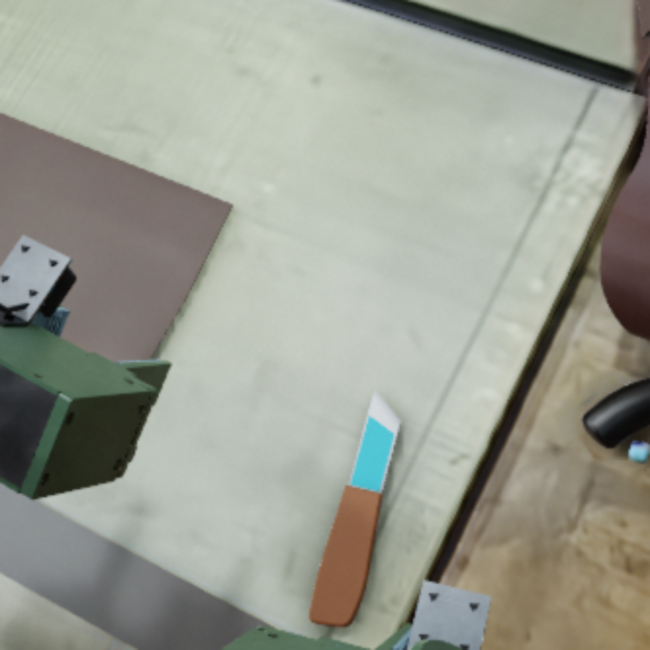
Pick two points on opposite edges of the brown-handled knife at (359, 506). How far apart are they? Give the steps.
True size: about 13.6 cm
Endpoints: (330, 626), (386, 403)
Size in pixels = sqrt((386 - 330)^2 + (626 - 403)^2) = 230 px
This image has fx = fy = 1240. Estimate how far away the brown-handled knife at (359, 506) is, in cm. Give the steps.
Distance from the camera = focal length * true size / size in pixels = 1240 * 13.6 / 230 = 73.3 cm
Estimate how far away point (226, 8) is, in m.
0.899
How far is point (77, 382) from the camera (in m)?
0.487
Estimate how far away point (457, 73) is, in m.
0.841
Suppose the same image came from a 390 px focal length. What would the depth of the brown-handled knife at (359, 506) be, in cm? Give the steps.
Distance from the camera = focal length * true size / size in pixels = 390 * 13.6 / 230 = 23.1 cm
